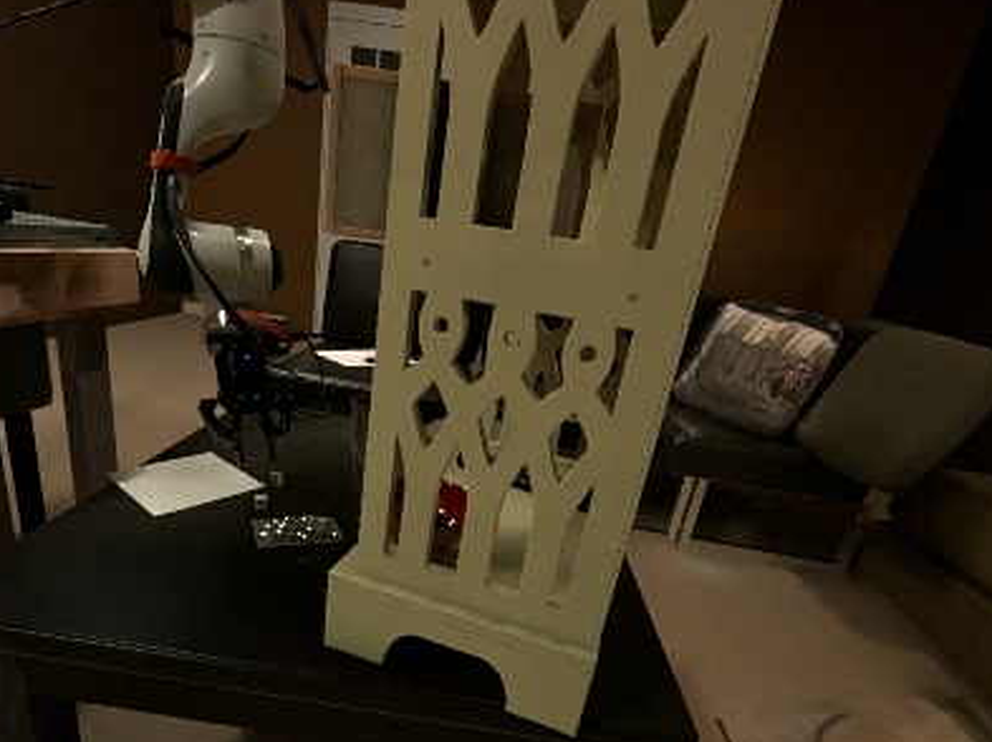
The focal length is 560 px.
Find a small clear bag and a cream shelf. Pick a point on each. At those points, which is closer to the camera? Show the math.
Small clear bag: pixel (268, 533), depth: about 76.8 cm
Cream shelf: pixel (508, 579), depth: about 58.9 cm
Depths: 58.9 < 76.8
Closer to the camera: cream shelf
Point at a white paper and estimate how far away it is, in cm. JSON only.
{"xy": [152, 493], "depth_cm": 83.2}
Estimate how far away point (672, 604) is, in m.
1.563
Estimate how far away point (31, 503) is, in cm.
138.7
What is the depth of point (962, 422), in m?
1.298
